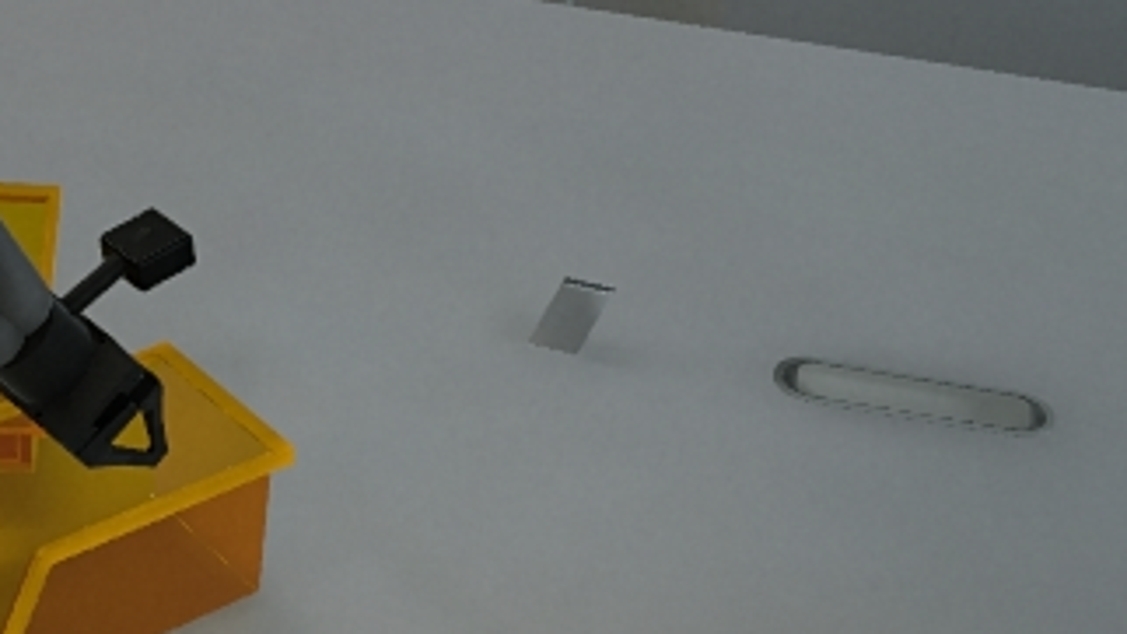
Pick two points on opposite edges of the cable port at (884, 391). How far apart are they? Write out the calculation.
Actual span ≈ 22.6 cm
Opposite edges: (773, 373), (1053, 419)
Span in the image = sqrt((1053 - 773)^2 + (419 - 373)^2) = 284 px
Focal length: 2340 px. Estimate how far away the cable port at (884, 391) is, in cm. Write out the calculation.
Distance from the camera = focal length * actual span / span in the image = 2340 * 22.6 / 284 = 186.2 cm
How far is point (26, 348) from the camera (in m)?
1.33
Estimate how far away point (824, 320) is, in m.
1.97
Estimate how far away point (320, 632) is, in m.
1.62
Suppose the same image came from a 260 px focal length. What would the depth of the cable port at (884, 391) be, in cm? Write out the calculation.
Distance from the camera = focal length * actual span / span in the image = 260 * 22.6 / 284 = 20.7 cm
